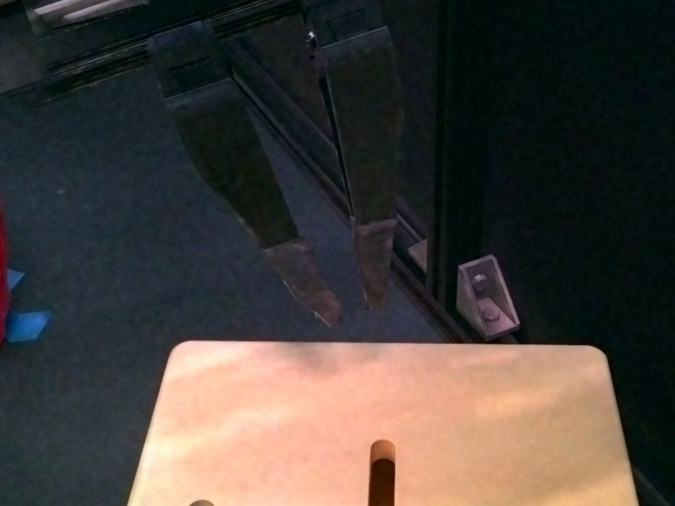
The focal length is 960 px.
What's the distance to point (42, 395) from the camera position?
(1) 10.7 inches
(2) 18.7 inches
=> (2) 18.7 inches
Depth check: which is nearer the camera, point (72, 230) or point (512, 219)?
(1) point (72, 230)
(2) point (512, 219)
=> (2) point (512, 219)
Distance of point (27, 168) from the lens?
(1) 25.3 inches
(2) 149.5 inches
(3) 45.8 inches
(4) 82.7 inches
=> (1) 25.3 inches
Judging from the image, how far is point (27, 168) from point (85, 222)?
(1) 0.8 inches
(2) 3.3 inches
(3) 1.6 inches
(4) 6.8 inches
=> (2) 3.3 inches
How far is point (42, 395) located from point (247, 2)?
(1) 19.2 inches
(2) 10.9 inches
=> (2) 10.9 inches
